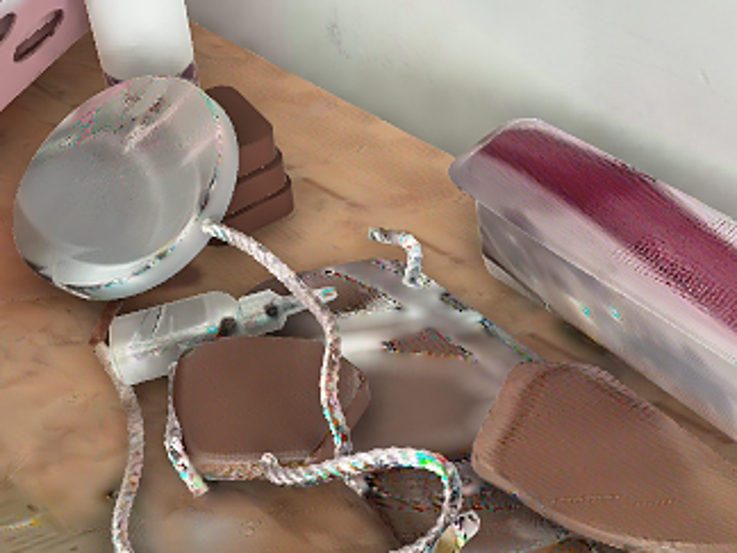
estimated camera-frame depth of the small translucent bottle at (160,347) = 22.1 inches
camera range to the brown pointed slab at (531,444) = 20.4 inches
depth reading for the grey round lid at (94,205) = 24.0 inches
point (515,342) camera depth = 22.6 inches
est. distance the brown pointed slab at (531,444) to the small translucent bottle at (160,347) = 6.1 inches
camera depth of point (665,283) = 20.1 inches
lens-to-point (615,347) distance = 22.3 inches
